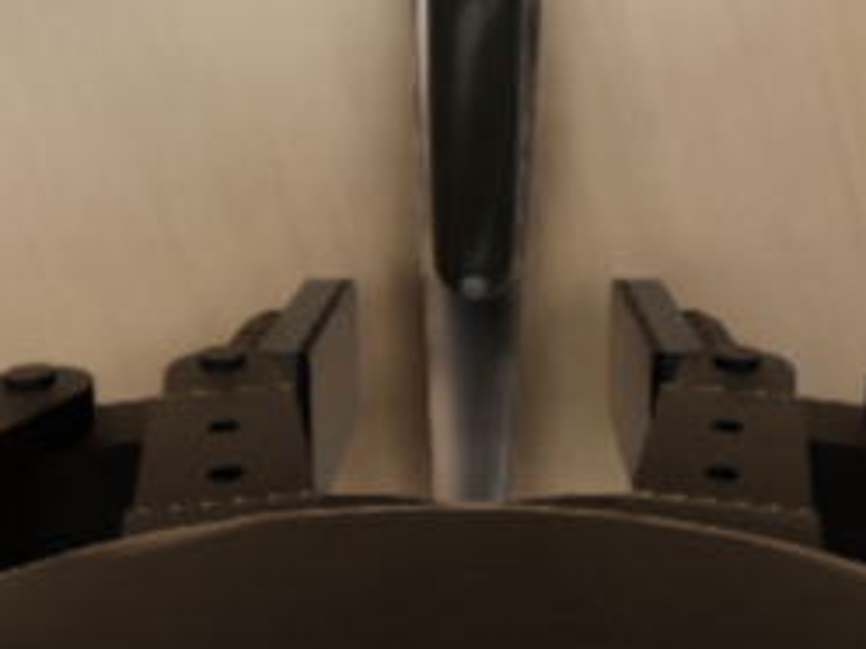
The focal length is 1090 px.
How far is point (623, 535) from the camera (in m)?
0.03
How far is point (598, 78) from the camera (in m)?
0.18
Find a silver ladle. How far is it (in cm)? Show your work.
Position in the image: (473, 92)
Edge pixels: (416, 92), (537, 92)
Span in pixels = 537 - 416 = 121 px
Physical span ≈ 1.9 cm
Distance = focal length × physical span / span in pixels = 1090 × 1.9 / 121 = 17.1 cm
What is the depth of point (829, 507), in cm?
10.9
